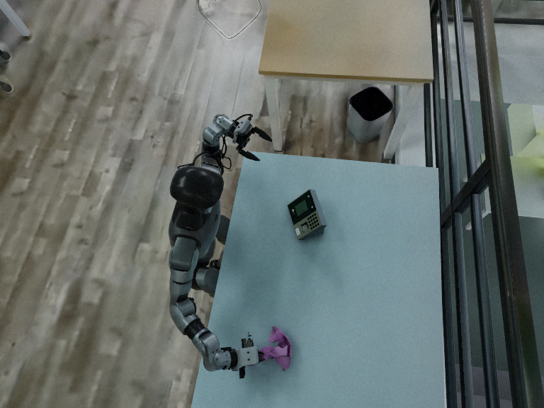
If I'm looking through this camera, how far away is the spot at pixel 167,392, in centimeters? No need to be exact. Return JSON.
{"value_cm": 196}
If I'm looking through this camera, how far away is the purple cloth seen at 280,351, in centimeters? No need to be exact. Return JSON.
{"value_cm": 123}
If I'm looking through this camera, how far away is the grey waste bin seen at 377,108, in centimeters? No need to be exact. Return JSON.
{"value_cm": 243}
If I'm looking through this camera, how far away is the spot at pixel 195,341, in centimeters? No need to be exact. Return JSON.
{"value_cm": 112}
If I'm looking through this camera, how far away is the spot at pixel 212,250, in centimeters? No need to be exact. Return JSON.
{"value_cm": 151}
If I'm looking through this camera, how far away is the spot at pixel 236,115, in centimeters? No need to be exact. Return JSON.
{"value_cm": 265}
Is it the case that the spot at pixel 173,376 lies farther from the camera than the spot at pixel 513,208? Return JSON.
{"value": true}
How far are the grey waste bin seen at 377,108 and the purple cloth seen at 280,351 from each other, in centimeters? No need to be exact. Return JSON.
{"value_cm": 174}
